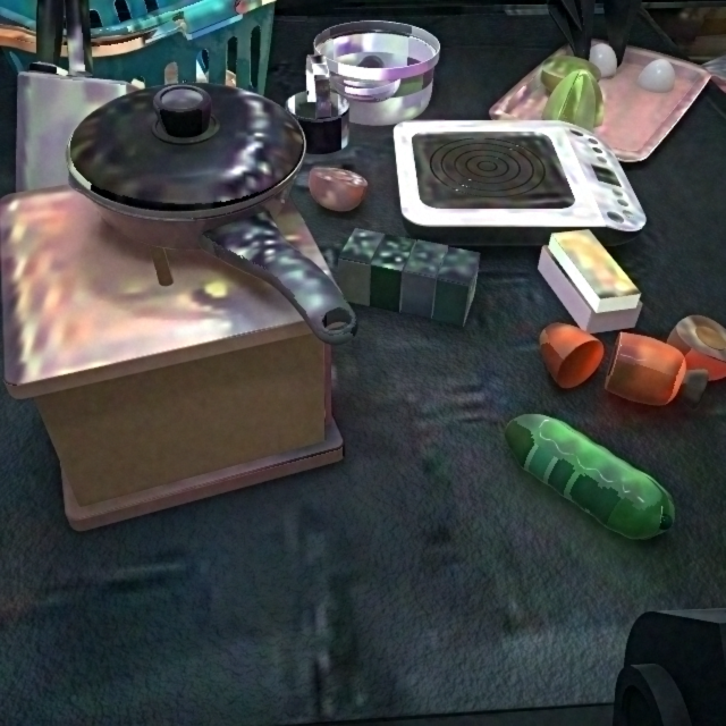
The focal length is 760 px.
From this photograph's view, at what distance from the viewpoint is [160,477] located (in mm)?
386

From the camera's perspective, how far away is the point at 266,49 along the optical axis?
67.2cm

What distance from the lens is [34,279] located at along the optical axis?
0.354 m

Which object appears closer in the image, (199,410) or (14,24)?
(199,410)

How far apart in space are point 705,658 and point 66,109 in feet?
1.432

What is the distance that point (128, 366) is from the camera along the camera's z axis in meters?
0.319

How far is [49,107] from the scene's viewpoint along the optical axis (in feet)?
1.487

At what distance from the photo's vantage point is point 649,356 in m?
0.427

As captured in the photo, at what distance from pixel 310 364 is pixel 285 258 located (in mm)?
67

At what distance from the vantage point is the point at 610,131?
690mm

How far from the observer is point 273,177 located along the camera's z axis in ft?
1.134

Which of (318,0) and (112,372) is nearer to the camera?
(112,372)

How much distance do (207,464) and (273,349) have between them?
8.1 centimetres

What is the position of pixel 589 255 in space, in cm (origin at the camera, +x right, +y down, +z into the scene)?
(15.1, -7.2, 50.4)

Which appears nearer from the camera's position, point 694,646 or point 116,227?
point 694,646

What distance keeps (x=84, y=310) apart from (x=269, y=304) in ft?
0.271

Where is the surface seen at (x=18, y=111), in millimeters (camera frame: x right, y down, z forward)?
(-208, -152, 456)
